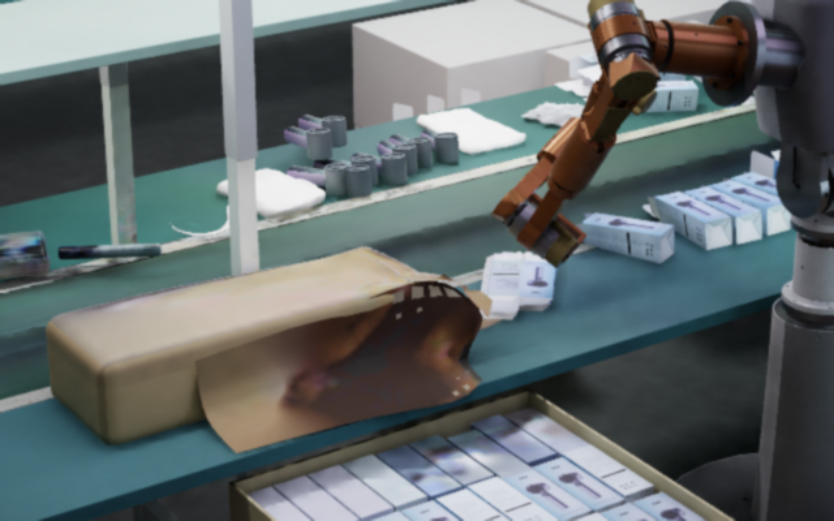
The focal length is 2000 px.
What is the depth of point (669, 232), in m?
3.678
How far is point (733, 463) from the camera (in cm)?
381.4
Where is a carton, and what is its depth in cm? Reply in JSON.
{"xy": [680, 215], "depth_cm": 375.7}
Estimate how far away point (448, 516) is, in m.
2.999
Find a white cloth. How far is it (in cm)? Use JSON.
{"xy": [276, 192], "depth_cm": 394.2}
